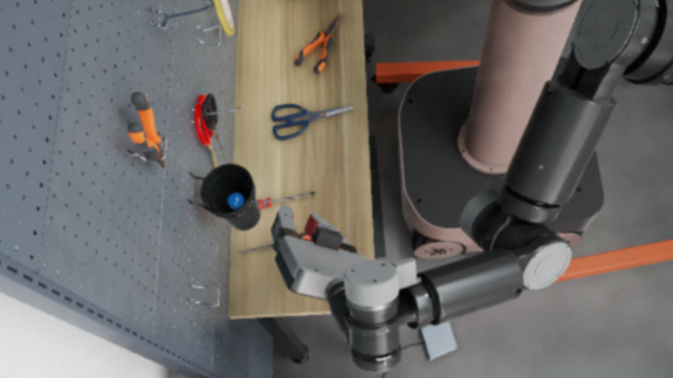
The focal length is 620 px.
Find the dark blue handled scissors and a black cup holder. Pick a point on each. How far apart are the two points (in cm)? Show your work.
Dark blue handled scissors: at (303, 112), depth ≈ 137.8 cm
Black cup holder: at (220, 183), depth ≈ 109.9 cm
Gap across the image ≈ 25.6 cm
Depth gap = 137.8 - 109.9 = 27.9 cm
Distance = √(gap across the image² + depth gap²) = √(25.6² + 27.9²) = 37.9 cm
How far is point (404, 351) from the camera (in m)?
1.822
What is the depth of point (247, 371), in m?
1.444
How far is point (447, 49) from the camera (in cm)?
208.2
